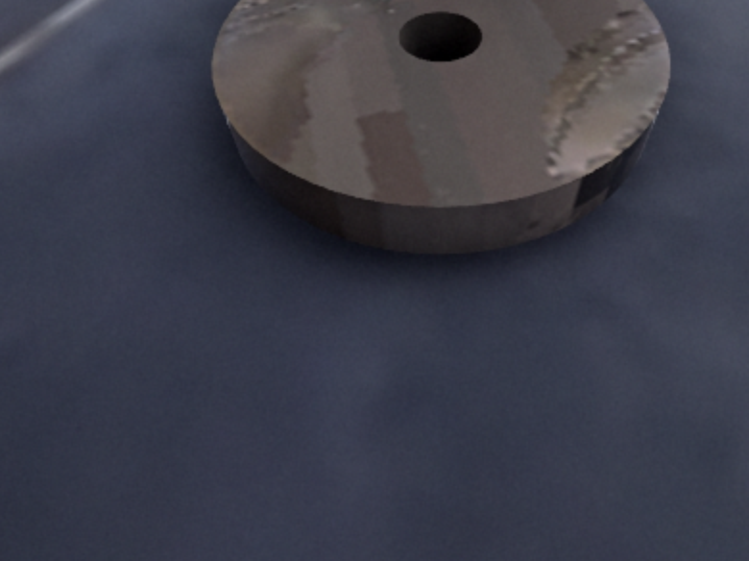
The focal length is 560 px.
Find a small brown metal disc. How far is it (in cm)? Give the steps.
Pixel: (515, 93)
Edges: (215, 90), (665, 90)
Size in pixels = 665 - 215 = 450 px
True size ~ 5.9 cm
Distance = focal length * true size / size in pixels = 560 * 5.9 / 450 = 7.3 cm
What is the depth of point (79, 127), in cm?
8.5
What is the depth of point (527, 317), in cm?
6.6
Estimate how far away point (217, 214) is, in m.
0.07
